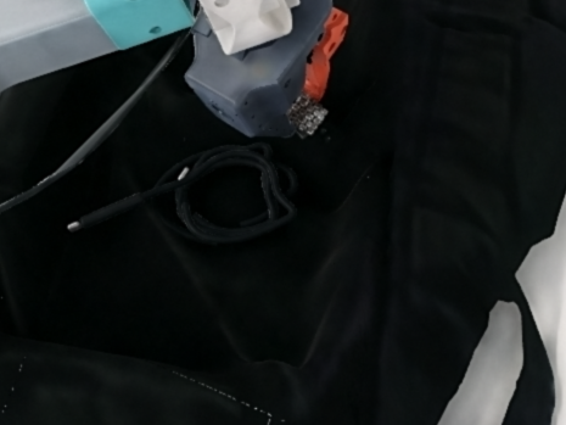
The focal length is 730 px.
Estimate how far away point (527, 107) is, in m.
0.38
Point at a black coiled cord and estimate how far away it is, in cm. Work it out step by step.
Position in the image: (196, 227)
Edges: (84, 216), (298, 184)
Apparent size = √((298 - 84)² + (216 - 184)²) = 216 px
Actual size ≈ 11.7 cm
Distance from the camera = focal length × actual size / apparent size = 730 × 11.7 / 216 = 39.5 cm
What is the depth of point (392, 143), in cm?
36.8
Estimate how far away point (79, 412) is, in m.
0.32
